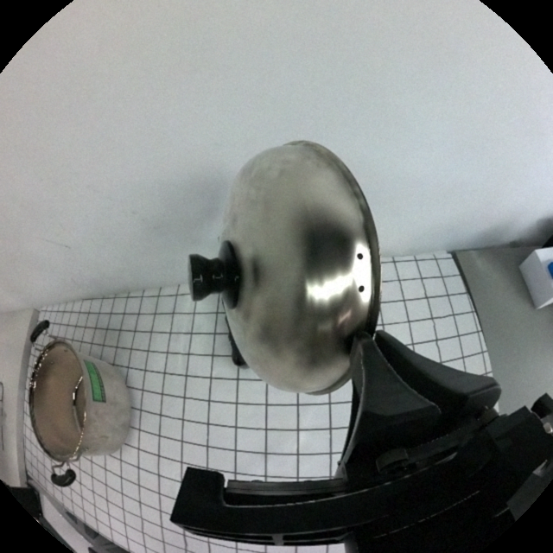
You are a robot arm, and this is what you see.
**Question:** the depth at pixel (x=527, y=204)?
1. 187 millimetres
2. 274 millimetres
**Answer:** 2. 274 millimetres

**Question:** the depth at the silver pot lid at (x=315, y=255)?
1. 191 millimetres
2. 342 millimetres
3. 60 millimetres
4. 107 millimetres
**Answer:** 4. 107 millimetres

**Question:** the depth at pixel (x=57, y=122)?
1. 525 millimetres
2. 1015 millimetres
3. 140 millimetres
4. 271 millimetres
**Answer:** 3. 140 millimetres

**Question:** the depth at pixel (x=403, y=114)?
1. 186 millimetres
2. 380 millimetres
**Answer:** 1. 186 millimetres

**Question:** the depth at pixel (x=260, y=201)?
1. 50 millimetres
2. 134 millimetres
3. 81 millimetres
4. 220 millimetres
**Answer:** 2. 134 millimetres

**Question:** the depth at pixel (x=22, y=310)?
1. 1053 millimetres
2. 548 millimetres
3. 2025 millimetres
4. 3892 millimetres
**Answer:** 2. 548 millimetres

